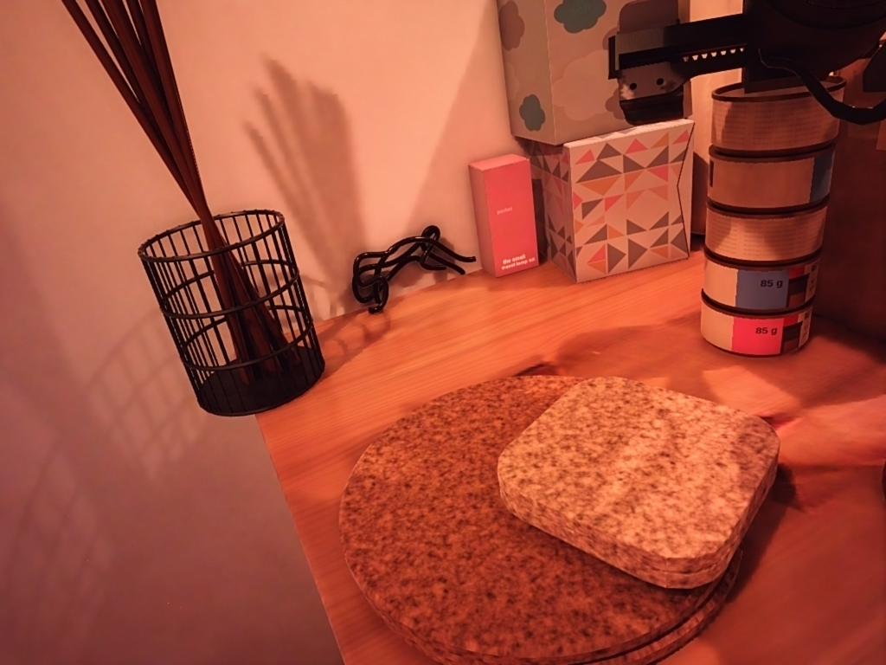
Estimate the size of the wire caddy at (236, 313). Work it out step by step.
True size ≈ 10.0 cm
Opposite edges: (170, 332), (305, 294)
Apparent size = √((305 - 170)² + (332 - 294)²) = 140 px
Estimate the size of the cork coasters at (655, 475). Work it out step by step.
True size ≈ 10.0 cm
Opposite edges: (538, 417), (750, 523)
Apparent size = √((750 - 538)² + (523 - 417)²) = 237 px
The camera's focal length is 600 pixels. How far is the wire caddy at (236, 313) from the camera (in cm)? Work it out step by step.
Distance from the camera = focal length · true size / apparent size = 600 · 10.0 / 140 = 42.9 cm
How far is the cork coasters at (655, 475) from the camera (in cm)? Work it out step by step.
Distance from the camera = focal length · true size / apparent size = 600 · 10.0 / 237 = 25.3 cm
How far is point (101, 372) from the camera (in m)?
0.490
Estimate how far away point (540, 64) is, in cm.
48.1
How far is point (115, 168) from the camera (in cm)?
44.4
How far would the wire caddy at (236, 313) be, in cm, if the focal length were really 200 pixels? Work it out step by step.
Distance from the camera = focal length · true size / apparent size = 200 · 10.0 / 140 = 14.3 cm
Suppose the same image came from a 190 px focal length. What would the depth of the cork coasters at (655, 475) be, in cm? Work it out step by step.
Distance from the camera = focal length · true size / apparent size = 190 · 10.0 / 237 = 8.0 cm
